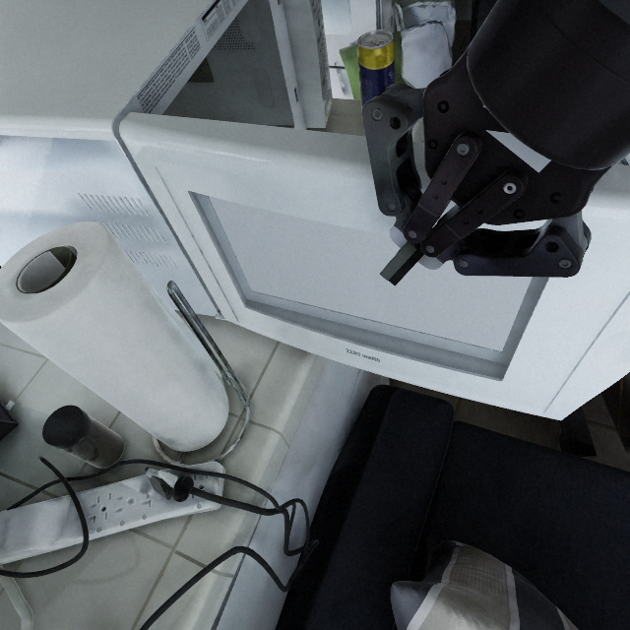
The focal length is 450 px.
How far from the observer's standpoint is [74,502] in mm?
470

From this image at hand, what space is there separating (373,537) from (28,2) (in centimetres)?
90.9

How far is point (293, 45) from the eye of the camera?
708 mm

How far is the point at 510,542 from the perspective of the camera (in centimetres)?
85.1

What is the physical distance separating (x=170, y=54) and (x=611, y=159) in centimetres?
42.4

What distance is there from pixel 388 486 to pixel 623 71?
74.8cm

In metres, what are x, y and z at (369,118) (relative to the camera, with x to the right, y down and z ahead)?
(0.026, -0.092, 0.211)

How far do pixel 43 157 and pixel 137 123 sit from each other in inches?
5.10

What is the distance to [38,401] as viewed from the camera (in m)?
0.600

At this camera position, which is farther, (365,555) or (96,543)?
(365,555)

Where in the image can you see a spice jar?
(79, 425)

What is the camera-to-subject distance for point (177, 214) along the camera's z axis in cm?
43.3

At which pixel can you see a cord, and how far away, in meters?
(131, 462), 0.491 meters

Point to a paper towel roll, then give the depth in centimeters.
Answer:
(118,337), 33.9 centimeters

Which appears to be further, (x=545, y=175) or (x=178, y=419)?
(x=178, y=419)

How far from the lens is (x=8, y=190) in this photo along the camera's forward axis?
49.1 centimetres

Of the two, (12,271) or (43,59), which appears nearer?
(12,271)

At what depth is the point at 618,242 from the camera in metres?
0.264

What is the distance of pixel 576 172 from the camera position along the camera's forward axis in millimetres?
177

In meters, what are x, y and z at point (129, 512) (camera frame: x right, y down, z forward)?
(-0.196, 0.208, 0.471)
